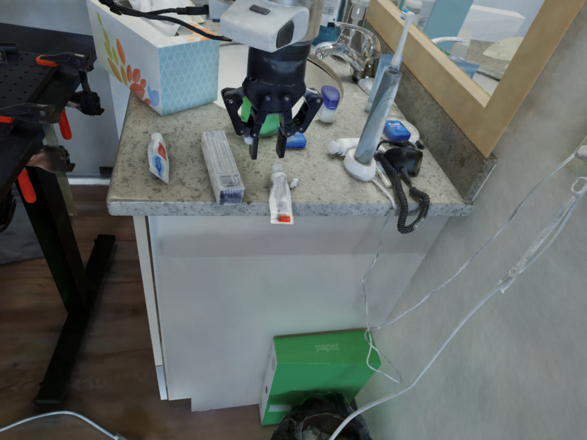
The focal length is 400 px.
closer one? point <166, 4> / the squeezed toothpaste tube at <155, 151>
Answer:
The squeezed toothpaste tube at <155, 151> is closer.
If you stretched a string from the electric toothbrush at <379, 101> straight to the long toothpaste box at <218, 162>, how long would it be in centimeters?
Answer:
I get 25.1 centimeters.
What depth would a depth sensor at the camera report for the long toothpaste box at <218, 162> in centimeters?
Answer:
I'd estimate 57.3 centimeters.
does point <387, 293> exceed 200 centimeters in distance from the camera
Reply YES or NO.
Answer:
NO
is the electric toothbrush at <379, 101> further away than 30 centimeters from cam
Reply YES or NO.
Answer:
YES
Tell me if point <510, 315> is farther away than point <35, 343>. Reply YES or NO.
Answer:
NO
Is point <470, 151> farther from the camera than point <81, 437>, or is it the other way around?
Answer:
Looks like point <81, 437>.
